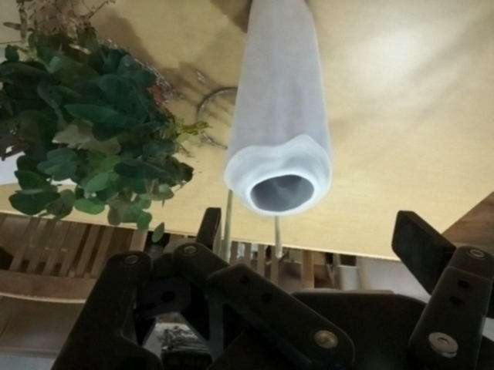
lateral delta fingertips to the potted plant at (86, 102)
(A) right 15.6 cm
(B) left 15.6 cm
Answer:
(B)
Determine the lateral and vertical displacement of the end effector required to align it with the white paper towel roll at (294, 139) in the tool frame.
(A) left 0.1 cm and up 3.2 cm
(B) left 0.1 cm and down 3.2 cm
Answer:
(A)
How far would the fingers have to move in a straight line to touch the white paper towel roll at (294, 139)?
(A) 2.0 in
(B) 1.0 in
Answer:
(A)
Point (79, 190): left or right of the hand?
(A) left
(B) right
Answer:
(A)
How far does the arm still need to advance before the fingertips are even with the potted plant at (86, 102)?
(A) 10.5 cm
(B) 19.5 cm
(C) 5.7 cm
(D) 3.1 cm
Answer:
(A)
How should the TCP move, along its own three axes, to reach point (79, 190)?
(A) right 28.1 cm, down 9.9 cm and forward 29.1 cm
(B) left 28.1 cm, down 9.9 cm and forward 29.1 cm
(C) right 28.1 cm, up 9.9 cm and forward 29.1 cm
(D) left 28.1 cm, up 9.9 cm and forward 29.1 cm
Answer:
(B)
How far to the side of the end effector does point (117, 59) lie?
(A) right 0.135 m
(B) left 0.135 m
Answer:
(B)
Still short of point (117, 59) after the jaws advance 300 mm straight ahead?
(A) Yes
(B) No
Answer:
(B)
